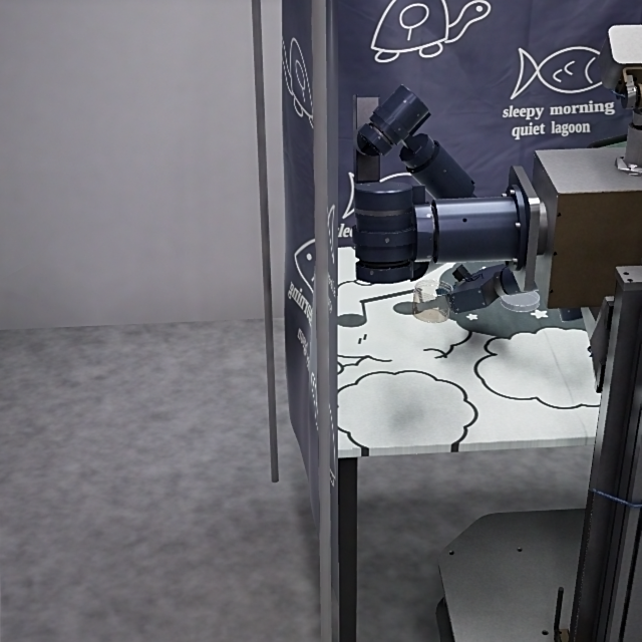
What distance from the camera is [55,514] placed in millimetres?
3138

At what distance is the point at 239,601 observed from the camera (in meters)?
2.856

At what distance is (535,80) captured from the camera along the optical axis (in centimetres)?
264.3

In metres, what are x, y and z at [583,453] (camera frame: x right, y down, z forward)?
(0.739, 0.374, 3.334)

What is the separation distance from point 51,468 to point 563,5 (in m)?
1.838

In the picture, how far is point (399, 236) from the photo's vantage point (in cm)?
184.8

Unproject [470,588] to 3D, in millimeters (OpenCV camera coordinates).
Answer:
(293, 523, 2317)

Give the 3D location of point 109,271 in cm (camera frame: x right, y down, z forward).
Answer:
(-68.8, -16.2, 385.7)

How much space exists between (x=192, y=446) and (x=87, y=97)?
43.04 inches

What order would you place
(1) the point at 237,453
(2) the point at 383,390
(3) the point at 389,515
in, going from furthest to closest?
(1) the point at 237,453 > (3) the point at 389,515 > (2) the point at 383,390

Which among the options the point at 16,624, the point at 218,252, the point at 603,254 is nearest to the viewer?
the point at 603,254

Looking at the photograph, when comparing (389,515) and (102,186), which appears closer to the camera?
(389,515)

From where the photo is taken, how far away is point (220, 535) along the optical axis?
3060 millimetres

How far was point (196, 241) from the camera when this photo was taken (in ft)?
12.535

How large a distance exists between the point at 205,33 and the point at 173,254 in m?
0.740

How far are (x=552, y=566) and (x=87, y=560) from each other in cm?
122.4

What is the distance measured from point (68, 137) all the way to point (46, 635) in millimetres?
1549

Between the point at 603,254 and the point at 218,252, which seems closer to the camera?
the point at 603,254

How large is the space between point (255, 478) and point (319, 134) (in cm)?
168.2

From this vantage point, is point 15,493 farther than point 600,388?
Yes

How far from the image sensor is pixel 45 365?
375.4 cm

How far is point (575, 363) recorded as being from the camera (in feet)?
7.799

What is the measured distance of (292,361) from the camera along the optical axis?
262.4 centimetres
